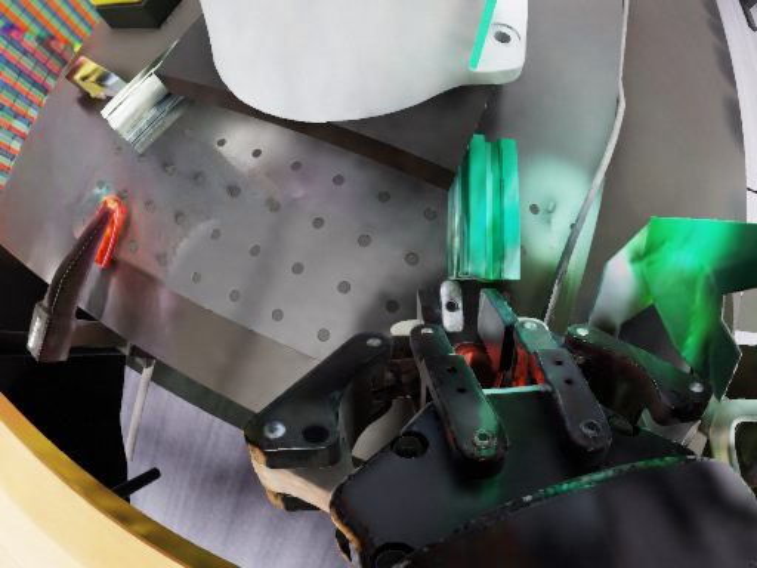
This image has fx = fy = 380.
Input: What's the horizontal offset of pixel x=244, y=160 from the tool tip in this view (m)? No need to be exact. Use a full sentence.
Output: The arm's lateral step to align the jaws with pixel x=244, y=160 is 0.11 metres to the left.
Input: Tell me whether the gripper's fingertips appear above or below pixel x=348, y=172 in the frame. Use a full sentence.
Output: The gripper's fingertips appear below pixel x=348, y=172 in the frame.
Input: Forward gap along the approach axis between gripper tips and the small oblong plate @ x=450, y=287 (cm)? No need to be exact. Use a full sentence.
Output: Along the tool axis, the small oblong plate @ x=450, y=287 sits beyond the tool tip by 1 centimetre.
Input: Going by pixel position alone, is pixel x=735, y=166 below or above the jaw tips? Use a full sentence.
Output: In the picture, pixel x=735, y=166 is above the jaw tips.
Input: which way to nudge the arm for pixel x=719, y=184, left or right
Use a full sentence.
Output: For alignment with pixel x=719, y=184, the direction of travel is right.
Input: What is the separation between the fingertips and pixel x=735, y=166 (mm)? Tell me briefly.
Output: Straight-line range from the fingertips to pixel x=735, y=166: 290 millimetres.
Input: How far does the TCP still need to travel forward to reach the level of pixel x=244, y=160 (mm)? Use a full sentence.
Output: In the gripper's forward direction, the gap from the tips to pixel x=244, y=160 measures 53 millimetres.
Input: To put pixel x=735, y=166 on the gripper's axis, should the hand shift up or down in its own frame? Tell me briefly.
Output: You'd move up.
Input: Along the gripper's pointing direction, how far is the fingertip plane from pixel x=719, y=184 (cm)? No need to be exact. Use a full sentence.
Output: Pixel x=719, y=184 lies ahead of the gripper tips, along the gripper axis, by 6 centimetres.
